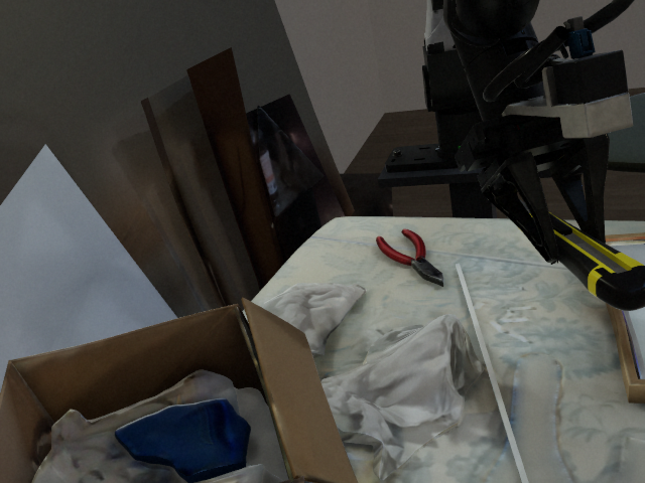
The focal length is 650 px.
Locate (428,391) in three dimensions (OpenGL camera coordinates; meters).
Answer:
(0.075, -0.106, -0.461)

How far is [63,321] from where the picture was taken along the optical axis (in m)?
1.069

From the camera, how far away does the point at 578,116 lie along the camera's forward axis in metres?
0.379

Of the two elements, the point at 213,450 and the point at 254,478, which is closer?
the point at 254,478

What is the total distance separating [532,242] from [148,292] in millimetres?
891

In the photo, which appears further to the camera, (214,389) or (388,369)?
(388,369)

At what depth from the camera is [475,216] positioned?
84.7 cm

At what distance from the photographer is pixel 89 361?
1.418ft

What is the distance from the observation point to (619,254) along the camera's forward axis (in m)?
0.426

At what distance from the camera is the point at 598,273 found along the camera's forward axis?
1.346ft

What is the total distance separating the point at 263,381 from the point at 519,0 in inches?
11.11

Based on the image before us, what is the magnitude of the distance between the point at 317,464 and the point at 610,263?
0.237 m

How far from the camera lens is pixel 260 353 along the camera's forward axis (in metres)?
0.384

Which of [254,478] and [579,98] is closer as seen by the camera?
[254,478]

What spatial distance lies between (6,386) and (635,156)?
102.7 centimetres

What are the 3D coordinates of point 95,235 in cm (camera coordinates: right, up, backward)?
(-40.9, 1.0, -117.4)

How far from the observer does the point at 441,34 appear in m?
0.734
